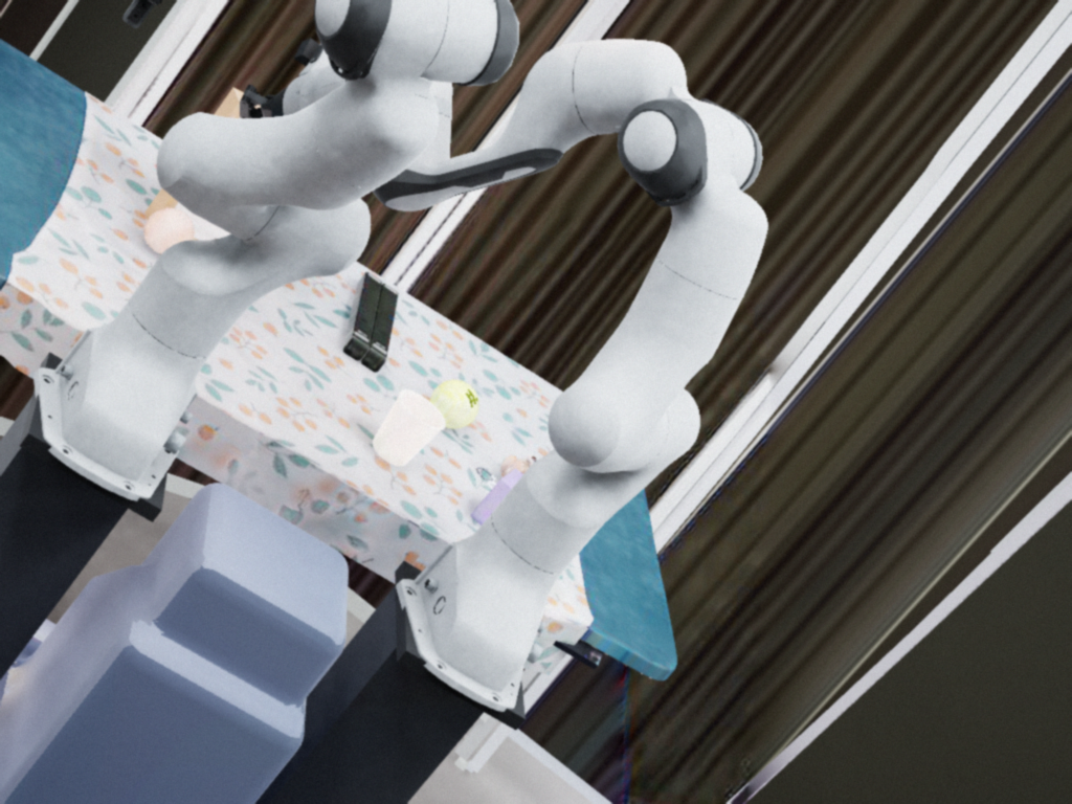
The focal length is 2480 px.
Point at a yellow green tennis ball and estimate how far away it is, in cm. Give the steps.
Pixel: (460, 394)
Edges: (443, 382), (469, 423)
Size in pixels = √((469 - 443)² + (423 - 382)²) = 49 px
Real size ≈ 6.9 cm
Distance = focal length × real size / size in pixels = 2480 × 6.9 / 49 = 349.2 cm
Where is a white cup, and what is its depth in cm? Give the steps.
Pixel: (410, 410)
Edges: (378, 454), (430, 402)
Size in pixels = √((430 - 378)² + (454 - 402)²) = 74 px
Real size ≈ 10.2 cm
Distance = focal length × real size / size in pixels = 2480 × 10.2 / 74 = 341.8 cm
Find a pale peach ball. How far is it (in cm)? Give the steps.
Pixel: (177, 225)
Edges: (145, 238), (190, 217)
Size in pixels = √((190 - 145)² + (238 - 217)²) = 50 px
Real size ≈ 6.6 cm
Distance = focal length × real size / size in pixels = 2480 × 6.6 / 50 = 327.4 cm
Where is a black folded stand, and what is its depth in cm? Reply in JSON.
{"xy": [371, 349], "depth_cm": 346.9}
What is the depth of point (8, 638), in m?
2.90
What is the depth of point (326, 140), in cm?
253.9
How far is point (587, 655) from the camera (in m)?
3.28
